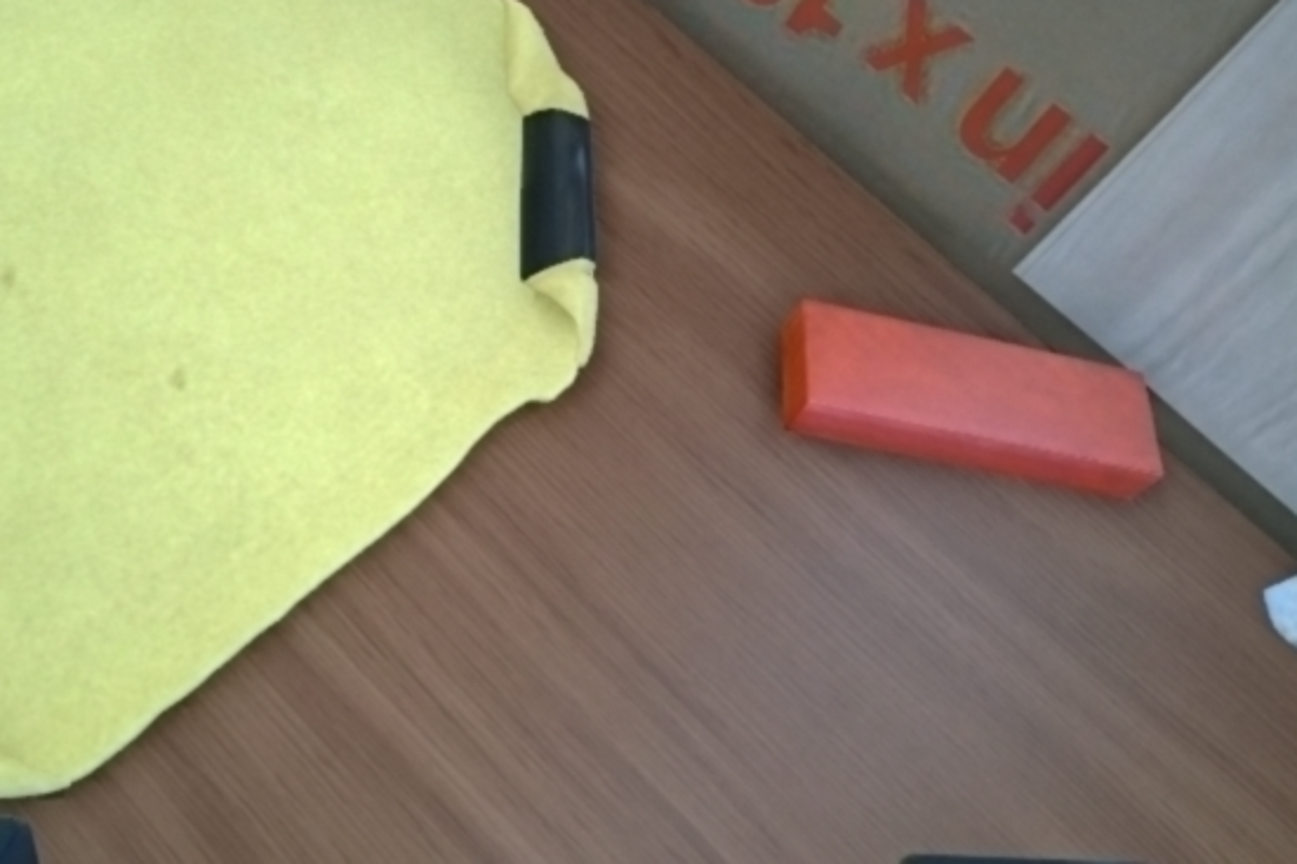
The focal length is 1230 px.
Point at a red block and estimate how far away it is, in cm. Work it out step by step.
Position in the image: (883, 373)
Edges: (781, 361), (1155, 436)
Span in pixels = √((1155 - 781)² + (436 - 361)²) = 381 px
Actual span ≈ 8.9 cm
Distance from the camera = focal length · actual span / span in pixels = 1230 · 8.9 / 381 = 28.7 cm
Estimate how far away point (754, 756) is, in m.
0.237
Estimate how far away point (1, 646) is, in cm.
21.3
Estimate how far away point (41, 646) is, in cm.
21.5
